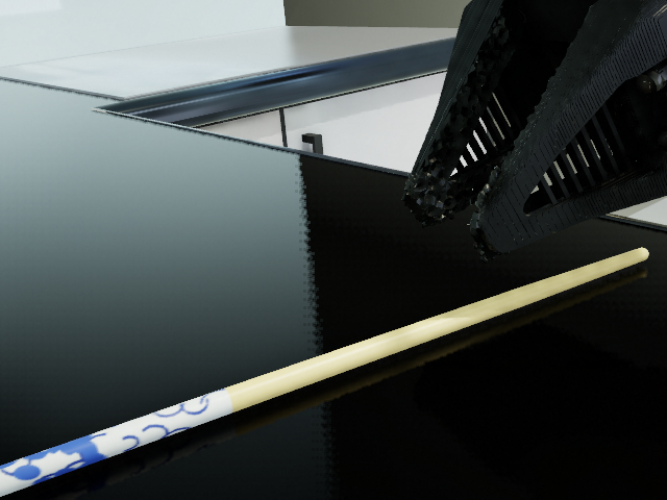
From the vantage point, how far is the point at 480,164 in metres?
0.27

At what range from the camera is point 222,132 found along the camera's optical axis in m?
0.86

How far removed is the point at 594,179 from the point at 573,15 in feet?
0.17

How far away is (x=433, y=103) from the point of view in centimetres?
106.9

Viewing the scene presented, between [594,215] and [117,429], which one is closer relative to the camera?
[117,429]

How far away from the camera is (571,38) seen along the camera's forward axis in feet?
0.83

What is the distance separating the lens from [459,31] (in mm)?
269

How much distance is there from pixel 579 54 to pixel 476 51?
44mm

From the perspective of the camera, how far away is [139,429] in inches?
7.79

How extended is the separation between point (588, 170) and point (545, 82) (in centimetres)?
5.4

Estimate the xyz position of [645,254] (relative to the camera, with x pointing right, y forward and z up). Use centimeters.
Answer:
(11.5, 28.2, -0.2)

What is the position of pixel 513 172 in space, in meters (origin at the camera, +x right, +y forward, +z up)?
(0.052, 0.223, 0.023)

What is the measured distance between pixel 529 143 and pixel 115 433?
14.0 cm

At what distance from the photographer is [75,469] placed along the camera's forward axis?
192 millimetres

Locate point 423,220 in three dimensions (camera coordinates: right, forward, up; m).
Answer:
(0.031, 0.263, 0.010)

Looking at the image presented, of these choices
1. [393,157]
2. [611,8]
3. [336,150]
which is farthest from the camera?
[393,157]

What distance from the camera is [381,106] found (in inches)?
39.68

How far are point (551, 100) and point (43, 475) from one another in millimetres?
170

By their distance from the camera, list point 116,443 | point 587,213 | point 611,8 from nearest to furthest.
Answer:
point 116,443, point 611,8, point 587,213

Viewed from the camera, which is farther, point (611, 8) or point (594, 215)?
point (594, 215)

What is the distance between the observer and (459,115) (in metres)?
0.26

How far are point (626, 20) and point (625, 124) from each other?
0.04 m
